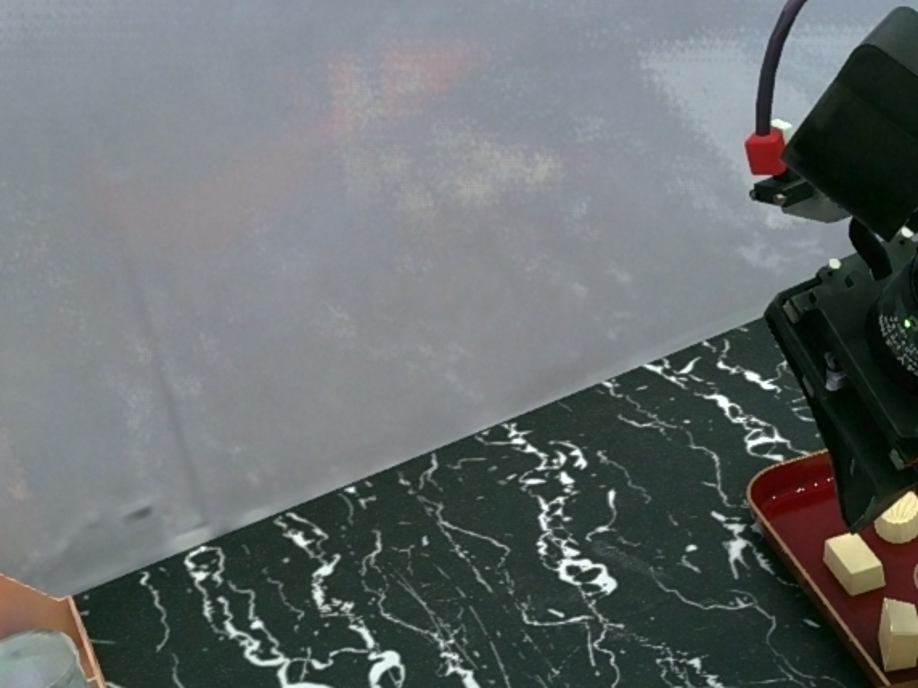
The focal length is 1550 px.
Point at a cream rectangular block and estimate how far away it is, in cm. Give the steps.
Pixel: (846, 561)
Edges: (834, 538), (872, 589)
Span in pixels = √((872 - 834)² + (589 - 538)²) = 64 px
Physical span ≈ 3.6 cm
Depth = focal length × physical span / span in pixels = 1550 × 3.6 / 64 = 87.2 cm
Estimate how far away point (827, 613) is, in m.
0.812
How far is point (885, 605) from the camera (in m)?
0.789
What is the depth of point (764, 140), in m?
0.675
